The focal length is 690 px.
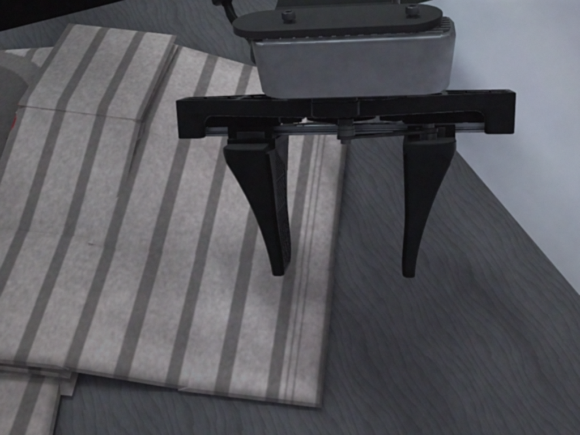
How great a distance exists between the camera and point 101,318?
1.213 ft

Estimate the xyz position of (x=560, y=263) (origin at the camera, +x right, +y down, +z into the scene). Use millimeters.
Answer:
(209, 36, 533)

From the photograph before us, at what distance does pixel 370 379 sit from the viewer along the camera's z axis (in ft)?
1.190

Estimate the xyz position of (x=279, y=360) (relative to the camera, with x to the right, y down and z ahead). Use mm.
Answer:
(-6, 75, 363)

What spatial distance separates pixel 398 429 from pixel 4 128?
307mm

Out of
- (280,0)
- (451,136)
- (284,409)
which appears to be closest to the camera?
(280,0)

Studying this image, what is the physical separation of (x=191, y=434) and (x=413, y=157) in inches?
6.84

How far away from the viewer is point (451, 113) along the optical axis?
0.331 meters

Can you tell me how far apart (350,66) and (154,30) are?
332 millimetres

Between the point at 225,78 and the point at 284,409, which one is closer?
the point at 284,409

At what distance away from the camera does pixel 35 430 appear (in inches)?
13.32

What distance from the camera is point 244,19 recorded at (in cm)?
25.8

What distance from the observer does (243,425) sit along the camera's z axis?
1.136ft

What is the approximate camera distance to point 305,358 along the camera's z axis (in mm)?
364

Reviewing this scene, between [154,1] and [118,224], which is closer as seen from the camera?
[118,224]

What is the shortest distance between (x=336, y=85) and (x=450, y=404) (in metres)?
0.190

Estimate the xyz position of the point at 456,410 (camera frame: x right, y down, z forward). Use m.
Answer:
(0.085, 0.099, 0.353)

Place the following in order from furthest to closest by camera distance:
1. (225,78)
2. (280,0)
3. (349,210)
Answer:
1. (225,78)
2. (349,210)
3. (280,0)

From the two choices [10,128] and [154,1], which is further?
[154,1]

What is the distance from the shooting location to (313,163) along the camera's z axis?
1.456 ft

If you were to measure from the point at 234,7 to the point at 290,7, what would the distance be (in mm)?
308

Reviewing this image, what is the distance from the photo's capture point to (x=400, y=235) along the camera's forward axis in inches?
16.56

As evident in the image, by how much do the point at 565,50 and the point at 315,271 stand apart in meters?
0.442
